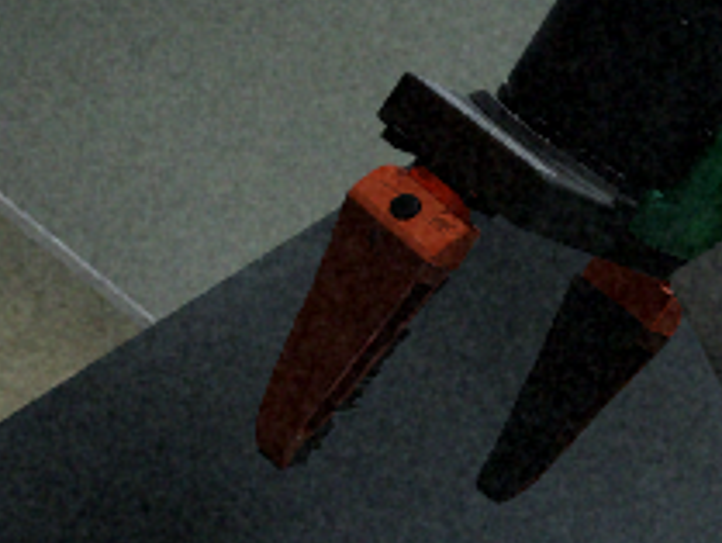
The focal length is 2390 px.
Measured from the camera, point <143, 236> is 169 cm away.
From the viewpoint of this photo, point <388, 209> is 54 cm away.
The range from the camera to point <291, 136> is 162 cm.
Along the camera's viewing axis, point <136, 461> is 72 cm out.
